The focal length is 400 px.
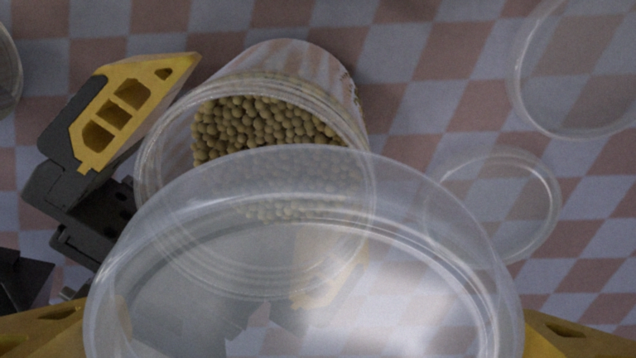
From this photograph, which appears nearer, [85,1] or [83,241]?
[83,241]

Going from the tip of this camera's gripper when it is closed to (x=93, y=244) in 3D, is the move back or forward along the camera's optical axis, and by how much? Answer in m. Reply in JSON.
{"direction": "forward", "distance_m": 0.079}

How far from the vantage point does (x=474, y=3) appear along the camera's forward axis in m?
0.206

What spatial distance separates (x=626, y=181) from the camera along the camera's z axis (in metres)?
0.246

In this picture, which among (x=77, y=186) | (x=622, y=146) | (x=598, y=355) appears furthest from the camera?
(x=622, y=146)

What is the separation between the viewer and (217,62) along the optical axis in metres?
0.223

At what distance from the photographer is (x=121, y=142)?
164 mm

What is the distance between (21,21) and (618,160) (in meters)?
0.349

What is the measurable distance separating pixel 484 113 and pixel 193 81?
0.167 m

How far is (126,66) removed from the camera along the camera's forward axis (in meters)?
0.161

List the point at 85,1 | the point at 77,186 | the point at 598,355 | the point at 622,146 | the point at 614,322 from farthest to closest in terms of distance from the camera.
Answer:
1. the point at 614,322
2. the point at 622,146
3. the point at 85,1
4. the point at 77,186
5. the point at 598,355

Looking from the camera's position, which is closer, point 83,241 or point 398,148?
point 83,241

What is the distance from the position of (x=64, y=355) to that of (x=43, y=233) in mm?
253

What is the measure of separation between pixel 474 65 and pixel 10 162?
11.33 inches

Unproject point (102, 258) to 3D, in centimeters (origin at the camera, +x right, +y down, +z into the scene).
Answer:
(-9.5, 3.5, 17.6)

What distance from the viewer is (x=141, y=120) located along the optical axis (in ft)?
0.542

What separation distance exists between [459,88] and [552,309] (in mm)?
186

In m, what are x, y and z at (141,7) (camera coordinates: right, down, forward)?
(-0.093, -0.091, 0.212)

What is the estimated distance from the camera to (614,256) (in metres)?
0.271

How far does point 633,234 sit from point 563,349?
0.833 feet

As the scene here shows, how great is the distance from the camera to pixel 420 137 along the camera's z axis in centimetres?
23.8

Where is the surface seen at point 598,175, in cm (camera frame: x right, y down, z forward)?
(17.1, -0.2, 24.5)

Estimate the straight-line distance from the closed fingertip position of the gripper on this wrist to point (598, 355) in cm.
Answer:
5.5

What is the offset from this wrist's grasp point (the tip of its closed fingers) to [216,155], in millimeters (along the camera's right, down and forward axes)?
(-44, -43, 89)

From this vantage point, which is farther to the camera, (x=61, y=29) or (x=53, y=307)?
(x=61, y=29)

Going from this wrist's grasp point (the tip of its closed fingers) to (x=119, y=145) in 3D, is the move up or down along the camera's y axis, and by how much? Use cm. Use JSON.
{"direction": "up", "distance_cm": 4.6}

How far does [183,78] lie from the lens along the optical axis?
0.177m
